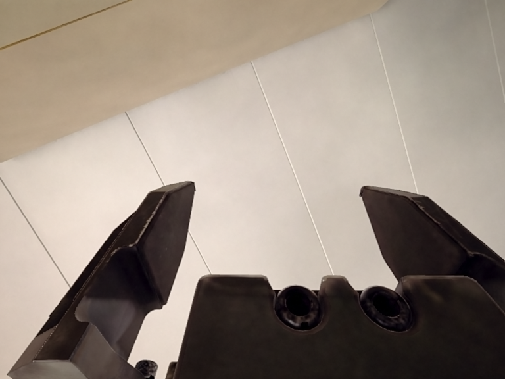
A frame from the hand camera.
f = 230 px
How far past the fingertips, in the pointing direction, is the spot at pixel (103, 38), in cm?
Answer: About 31.2 centimetres.
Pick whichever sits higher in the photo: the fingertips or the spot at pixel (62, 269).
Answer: The fingertips are higher in the photo.
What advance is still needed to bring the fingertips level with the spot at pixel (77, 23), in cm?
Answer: I'd say 26.7 centimetres.
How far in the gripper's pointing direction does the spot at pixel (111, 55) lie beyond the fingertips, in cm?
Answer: About 35.2 centimetres.
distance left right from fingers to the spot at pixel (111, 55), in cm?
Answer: Close to 25.4 centimetres left.
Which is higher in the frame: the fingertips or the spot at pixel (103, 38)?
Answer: In the frame, the spot at pixel (103, 38) appears higher than the fingertips.
